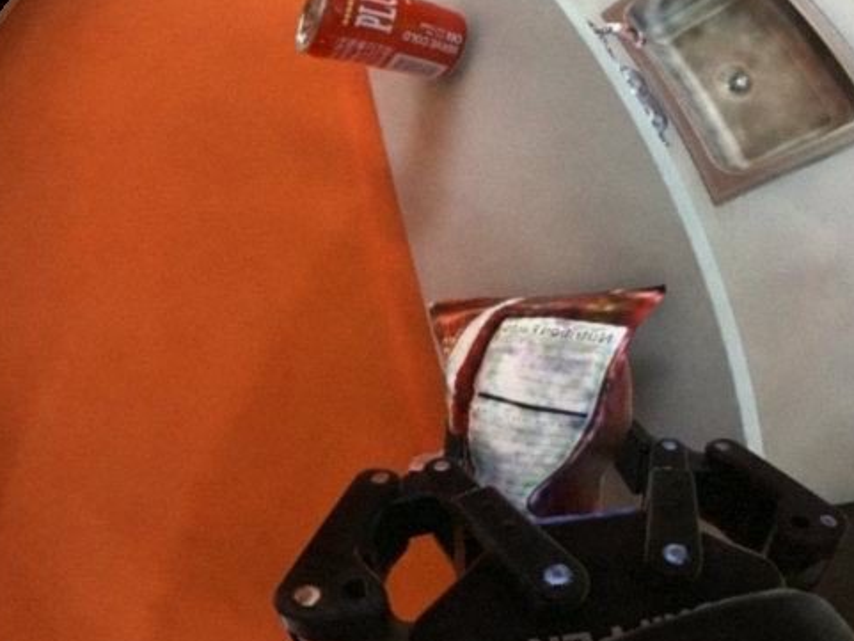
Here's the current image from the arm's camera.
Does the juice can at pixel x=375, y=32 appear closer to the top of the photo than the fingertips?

yes

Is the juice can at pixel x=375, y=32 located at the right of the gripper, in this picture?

no

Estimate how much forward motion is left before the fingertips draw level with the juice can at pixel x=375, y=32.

about 6.6 centimeters

